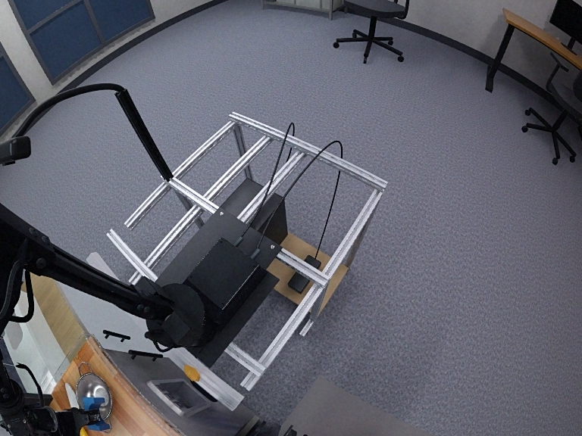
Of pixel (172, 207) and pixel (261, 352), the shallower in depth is pixel (261, 352).
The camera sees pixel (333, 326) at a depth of 983 millimeters.
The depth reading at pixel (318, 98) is 1683 millimeters.
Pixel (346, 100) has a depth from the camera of 1666 millimeters.
